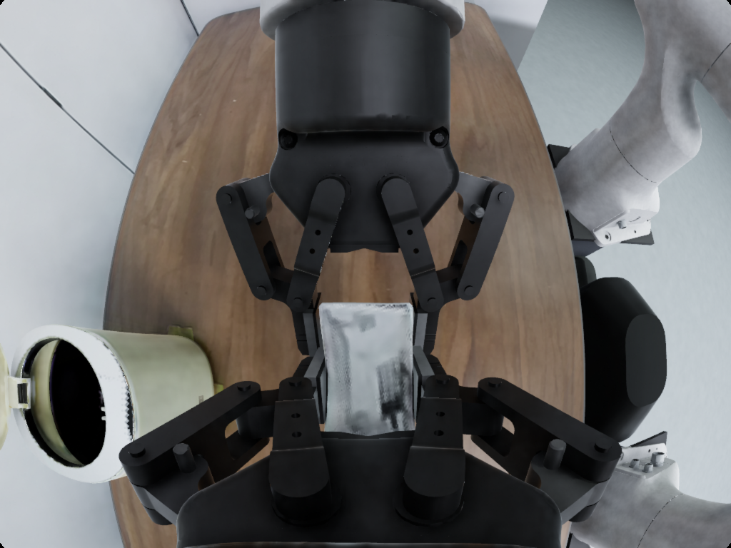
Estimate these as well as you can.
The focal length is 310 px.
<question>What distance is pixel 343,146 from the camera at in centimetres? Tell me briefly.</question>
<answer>Pixel 343,146 sits about 12.1cm away.</answer>
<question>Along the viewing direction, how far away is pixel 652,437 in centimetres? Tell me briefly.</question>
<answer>About 30.3cm.</answer>
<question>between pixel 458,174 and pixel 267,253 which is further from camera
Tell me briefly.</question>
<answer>The more distant is pixel 267,253.</answer>
